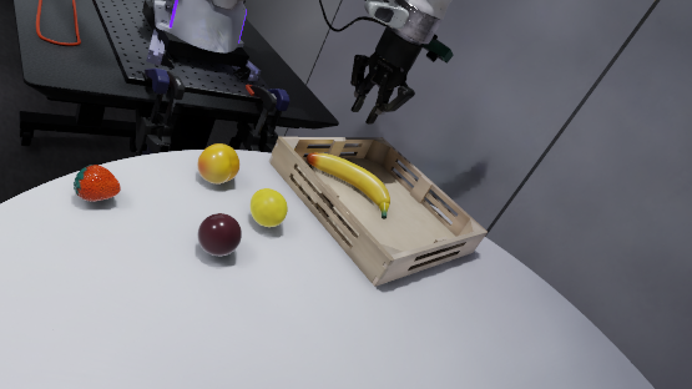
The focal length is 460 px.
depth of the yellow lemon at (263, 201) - 63.8 cm
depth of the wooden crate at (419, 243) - 80.0 cm
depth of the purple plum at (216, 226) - 55.4 cm
